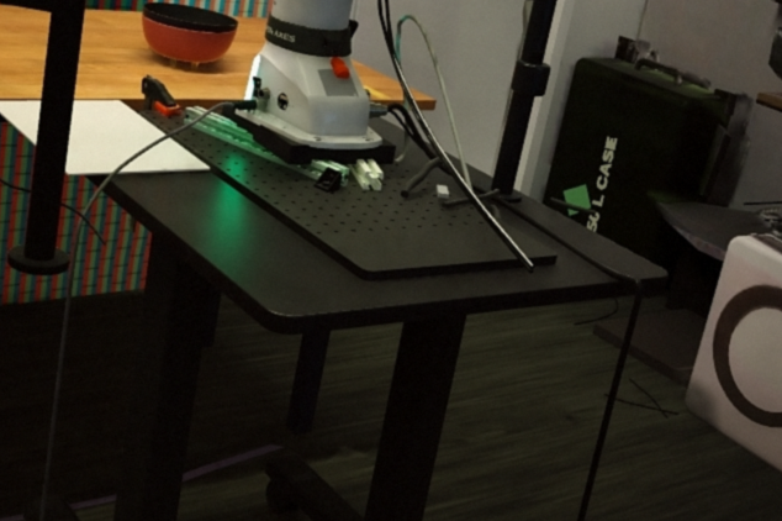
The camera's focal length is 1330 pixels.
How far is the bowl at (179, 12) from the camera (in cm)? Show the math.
Physical size ≈ 16.5 cm
Edges: (143, 10), (237, 26)
Size in pixels = √((237 - 143)² + (26 - 10)²) = 95 px
Depth = focal length × physical size / size in pixels = 1330 × 16.5 / 95 = 231.0 cm
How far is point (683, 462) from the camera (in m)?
2.894
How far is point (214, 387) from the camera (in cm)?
281.3
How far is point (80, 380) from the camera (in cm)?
272.8
